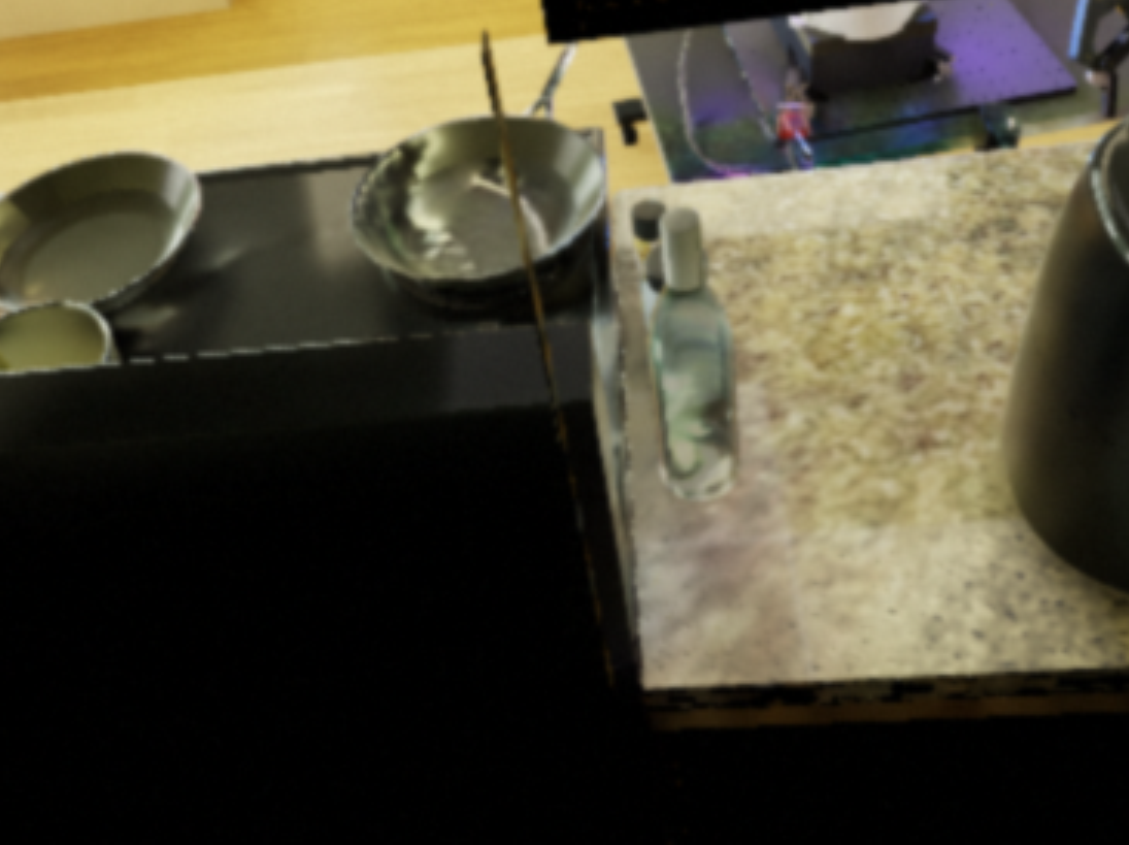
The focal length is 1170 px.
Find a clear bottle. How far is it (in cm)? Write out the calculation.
Position in the image: (688, 456)
Opposite edges: (653, 394), (735, 387)
Size in pixels = √((735 - 653)² + (394 - 387)²) = 82 px
True size ≈ 6.5 cm
Distance = focal length · true size / size in pixels = 1170 · 6.5 / 82 = 92.7 cm
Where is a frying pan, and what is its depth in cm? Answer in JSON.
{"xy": [128, 218], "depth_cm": 134.7}
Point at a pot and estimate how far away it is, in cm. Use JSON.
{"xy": [4, 335], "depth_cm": 109.9}
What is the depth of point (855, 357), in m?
1.10
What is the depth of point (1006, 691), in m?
0.89
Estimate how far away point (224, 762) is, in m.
1.03
